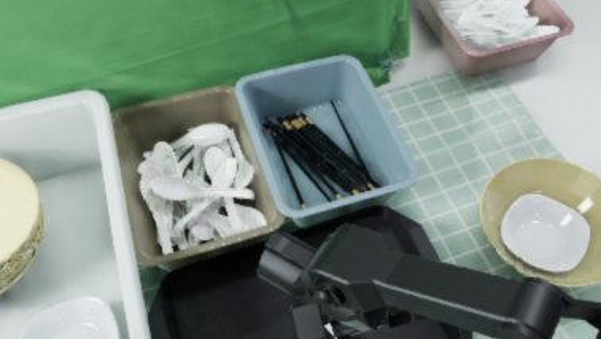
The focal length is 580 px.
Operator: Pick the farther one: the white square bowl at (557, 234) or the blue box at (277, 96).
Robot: I'd go with the blue box.
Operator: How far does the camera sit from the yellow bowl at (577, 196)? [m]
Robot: It's 0.889 m away.
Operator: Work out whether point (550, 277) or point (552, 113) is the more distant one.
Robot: Probably point (552, 113).
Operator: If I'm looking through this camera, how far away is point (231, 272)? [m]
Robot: 0.886 m or so.
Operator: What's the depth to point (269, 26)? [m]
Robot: Looks like 0.956 m.
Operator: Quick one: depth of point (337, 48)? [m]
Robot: It's about 1.043 m away.
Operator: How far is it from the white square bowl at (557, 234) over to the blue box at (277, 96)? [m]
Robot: Best guess: 0.523 m.
